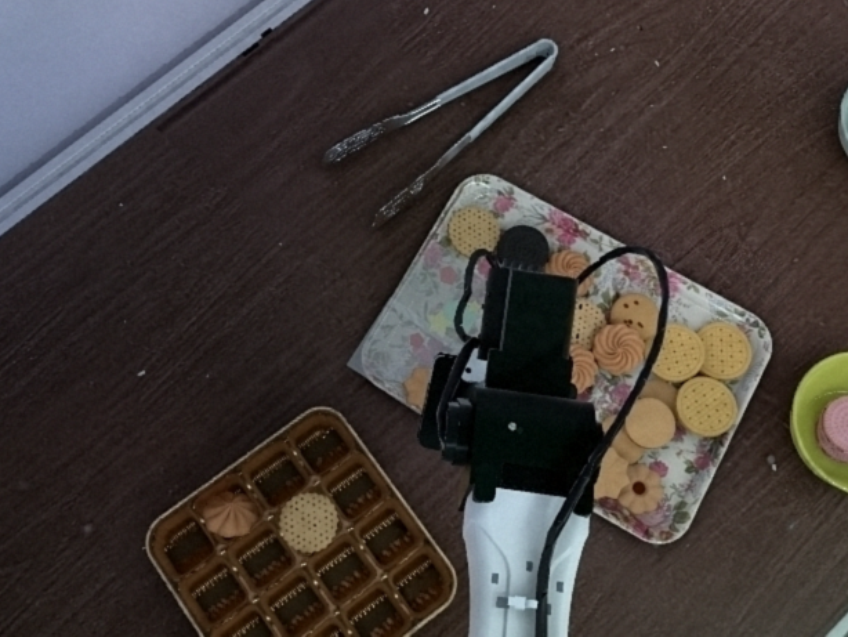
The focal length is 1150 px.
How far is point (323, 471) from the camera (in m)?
0.941
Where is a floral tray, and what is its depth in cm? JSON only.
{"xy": [702, 458], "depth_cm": 95.7}
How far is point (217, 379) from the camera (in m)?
0.981
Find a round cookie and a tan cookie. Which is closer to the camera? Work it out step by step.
Round cookie: at (310, 535), depth ≈ 90.9 cm
Tan cookie: at (473, 220), depth ≈ 101.5 cm
Depths: 90.9 < 101.5
Answer: round cookie
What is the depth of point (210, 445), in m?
0.963
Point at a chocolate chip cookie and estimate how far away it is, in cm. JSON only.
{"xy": [636, 314], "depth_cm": 98.6}
